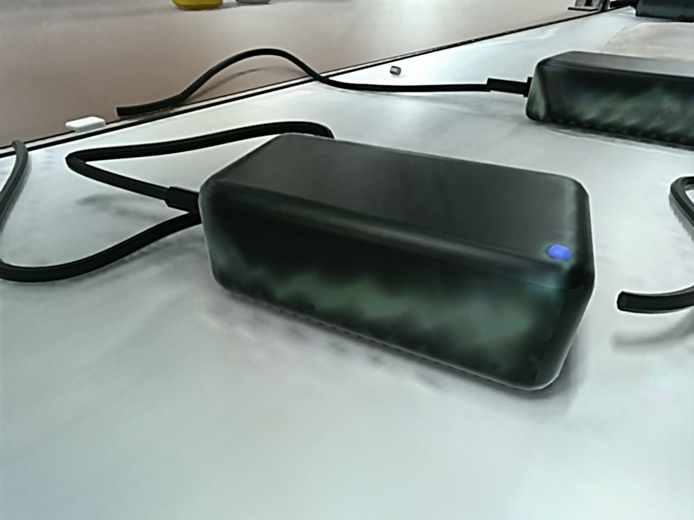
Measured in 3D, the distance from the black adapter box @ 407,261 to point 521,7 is 78 centimetres.
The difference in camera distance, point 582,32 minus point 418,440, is 44 centimetres.
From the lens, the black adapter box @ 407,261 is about 9 centimetres away.
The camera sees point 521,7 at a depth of 71 centimetres.
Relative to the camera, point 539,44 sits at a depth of 45 centimetres.
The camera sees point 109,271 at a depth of 13 centimetres.
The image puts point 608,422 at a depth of 9 centimetres.
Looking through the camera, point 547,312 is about 8 centimetres away.
